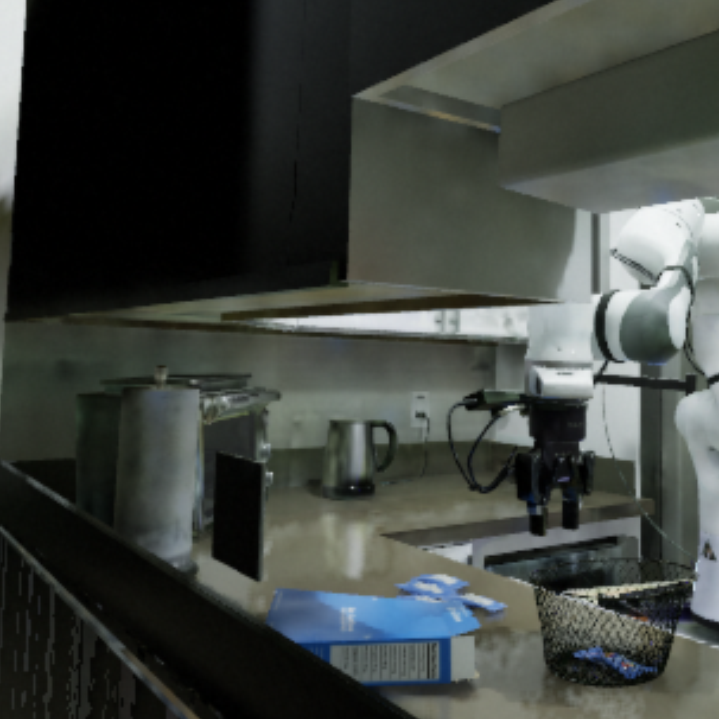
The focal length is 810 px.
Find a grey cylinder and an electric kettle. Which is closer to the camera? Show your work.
Grey cylinder: pixel (153, 525), depth ≈ 132.1 cm
Electric kettle: pixel (345, 444), depth ≈ 211.2 cm
Compare the depths: 132.1 < 211.2
Closer to the camera: grey cylinder
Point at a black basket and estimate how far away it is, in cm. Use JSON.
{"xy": [554, 670], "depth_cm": 94.9}
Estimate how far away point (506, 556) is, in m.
2.010
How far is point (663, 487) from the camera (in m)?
2.253
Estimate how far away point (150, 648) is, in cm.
100.5
